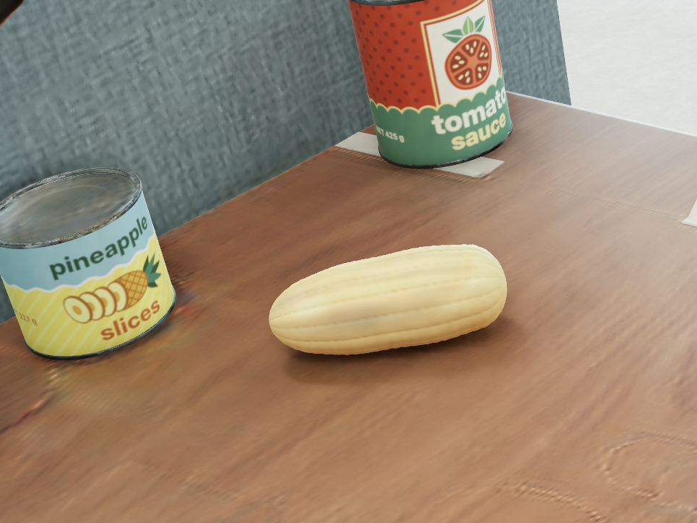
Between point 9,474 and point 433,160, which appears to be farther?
point 433,160

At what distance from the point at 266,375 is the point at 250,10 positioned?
0.668ft

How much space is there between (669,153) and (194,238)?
21.3 cm

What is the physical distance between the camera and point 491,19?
24.66 inches

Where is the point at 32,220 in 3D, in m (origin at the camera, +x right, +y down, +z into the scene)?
(-0.126, -0.016, 0.552)

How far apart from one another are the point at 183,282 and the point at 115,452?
118mm

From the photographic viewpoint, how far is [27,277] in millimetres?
538

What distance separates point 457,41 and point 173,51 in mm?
127

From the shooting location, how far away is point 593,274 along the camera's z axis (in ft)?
1.74

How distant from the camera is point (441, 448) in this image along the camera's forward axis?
45.4 cm

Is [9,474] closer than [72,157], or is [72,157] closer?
[9,474]

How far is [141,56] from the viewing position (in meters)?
0.61

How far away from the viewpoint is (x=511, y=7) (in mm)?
748

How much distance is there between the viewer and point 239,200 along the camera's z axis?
653 mm

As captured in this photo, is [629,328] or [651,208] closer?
[629,328]

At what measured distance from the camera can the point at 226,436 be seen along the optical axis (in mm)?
485

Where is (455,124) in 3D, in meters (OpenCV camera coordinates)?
(0.048, -0.062, 0.628)
